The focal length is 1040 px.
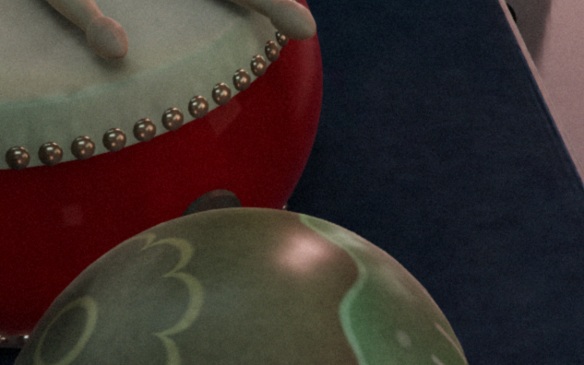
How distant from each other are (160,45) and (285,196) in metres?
0.09

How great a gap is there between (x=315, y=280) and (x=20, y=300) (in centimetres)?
28.2

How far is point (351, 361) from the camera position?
114 millimetres

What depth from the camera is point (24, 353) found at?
0.13 m

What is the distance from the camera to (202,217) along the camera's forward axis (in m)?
0.13

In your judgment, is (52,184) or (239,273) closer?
(239,273)

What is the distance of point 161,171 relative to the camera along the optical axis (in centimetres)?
37.1

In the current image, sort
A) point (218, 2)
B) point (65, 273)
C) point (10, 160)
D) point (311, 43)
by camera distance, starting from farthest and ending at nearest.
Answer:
point (311, 43) → point (218, 2) → point (65, 273) → point (10, 160)

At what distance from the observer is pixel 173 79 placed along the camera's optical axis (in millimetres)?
368

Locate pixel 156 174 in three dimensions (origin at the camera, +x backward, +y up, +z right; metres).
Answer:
(-0.370, 0.003, -0.048)

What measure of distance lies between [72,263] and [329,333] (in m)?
0.27

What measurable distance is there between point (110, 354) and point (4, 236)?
260 mm

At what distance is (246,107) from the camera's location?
391 mm

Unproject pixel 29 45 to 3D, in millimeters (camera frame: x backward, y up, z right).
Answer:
(-376, 50, -95)

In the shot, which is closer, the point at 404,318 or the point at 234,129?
the point at 404,318

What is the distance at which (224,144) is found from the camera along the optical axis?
385 mm

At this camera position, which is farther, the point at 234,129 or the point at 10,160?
the point at 234,129

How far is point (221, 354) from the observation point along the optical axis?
0.366ft

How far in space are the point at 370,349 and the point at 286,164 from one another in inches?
12.01

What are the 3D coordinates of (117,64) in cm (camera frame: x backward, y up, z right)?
(-36.6, 4.2, -6.2)

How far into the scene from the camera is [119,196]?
1.200 ft

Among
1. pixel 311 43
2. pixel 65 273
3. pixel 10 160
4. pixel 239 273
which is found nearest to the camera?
pixel 239 273
